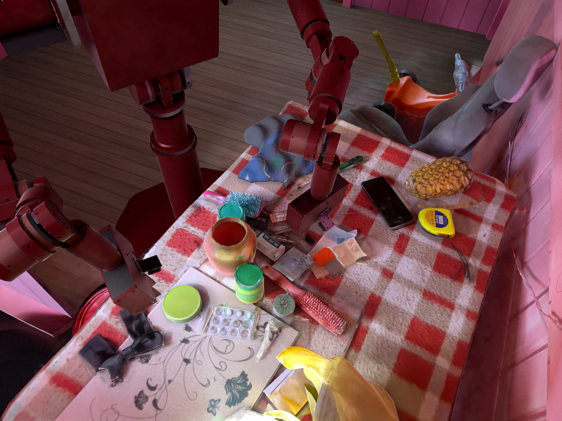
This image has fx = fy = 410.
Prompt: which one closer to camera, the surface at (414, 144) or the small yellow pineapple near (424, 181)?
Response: the small yellow pineapple near (424, 181)

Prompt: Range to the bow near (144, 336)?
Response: approximately 85.5 centimeters

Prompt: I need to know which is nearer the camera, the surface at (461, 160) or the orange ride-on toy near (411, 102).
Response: the surface at (461, 160)

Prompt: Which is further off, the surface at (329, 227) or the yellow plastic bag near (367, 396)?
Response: the surface at (329, 227)

